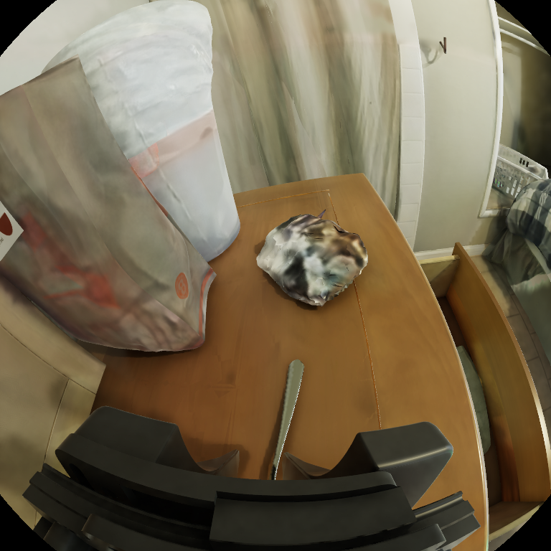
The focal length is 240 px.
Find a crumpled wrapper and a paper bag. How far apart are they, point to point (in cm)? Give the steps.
Crumpled wrapper: pixel (306, 257), depth ≈ 24.9 cm
Paper bag: pixel (132, 285), depth ≈ 17.5 cm
Gap in the image plane ≈ 15.2 cm
Depth gap = 24.9 - 17.5 = 7.4 cm
Total distance = sqrt(gap in the image plane^2 + depth gap^2) = sqrt(15.2^2 + 7.4^2) = 16.9 cm
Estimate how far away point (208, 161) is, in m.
0.263
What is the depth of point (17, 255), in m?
0.112
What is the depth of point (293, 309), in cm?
24.6
